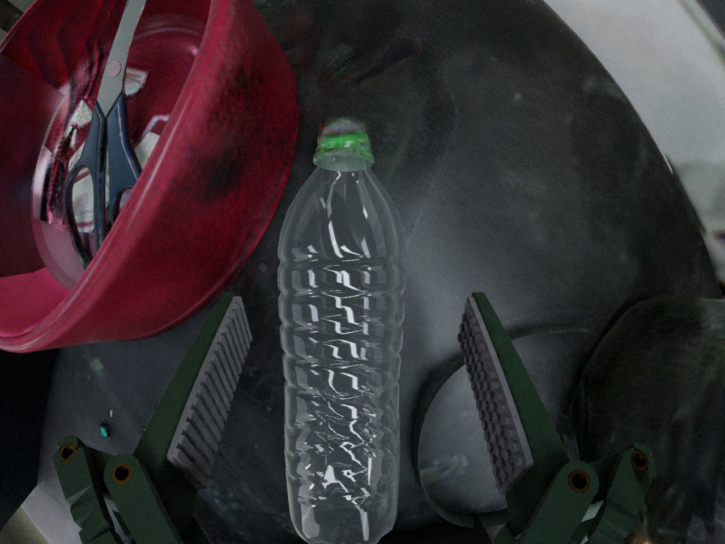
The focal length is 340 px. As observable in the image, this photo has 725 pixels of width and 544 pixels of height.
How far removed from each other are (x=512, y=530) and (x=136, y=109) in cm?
28.6

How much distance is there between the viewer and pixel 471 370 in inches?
4.44

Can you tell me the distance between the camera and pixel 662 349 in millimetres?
126

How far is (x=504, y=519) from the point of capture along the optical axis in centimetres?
17.8

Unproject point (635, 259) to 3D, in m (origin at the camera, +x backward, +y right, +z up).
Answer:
(-0.193, 0.202, 0.009)

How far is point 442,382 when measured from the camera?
179mm

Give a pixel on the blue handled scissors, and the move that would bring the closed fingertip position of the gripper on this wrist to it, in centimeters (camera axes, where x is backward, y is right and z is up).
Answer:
(127, 170), offset (-0.7, -12.1, 6.5)

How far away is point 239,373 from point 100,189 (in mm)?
137

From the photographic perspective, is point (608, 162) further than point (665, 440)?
Yes

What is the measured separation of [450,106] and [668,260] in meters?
0.21

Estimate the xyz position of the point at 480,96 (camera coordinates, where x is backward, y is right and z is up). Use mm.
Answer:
(-195, 78, 117)

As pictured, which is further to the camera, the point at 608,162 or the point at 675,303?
the point at 608,162

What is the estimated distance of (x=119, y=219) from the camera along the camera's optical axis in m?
0.09

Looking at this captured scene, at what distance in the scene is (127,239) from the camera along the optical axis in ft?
0.31

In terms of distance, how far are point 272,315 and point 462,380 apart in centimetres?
12.2

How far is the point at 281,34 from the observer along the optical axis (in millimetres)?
197

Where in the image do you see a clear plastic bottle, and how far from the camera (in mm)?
(356, 258), 135 mm

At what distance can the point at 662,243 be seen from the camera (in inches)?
7.60
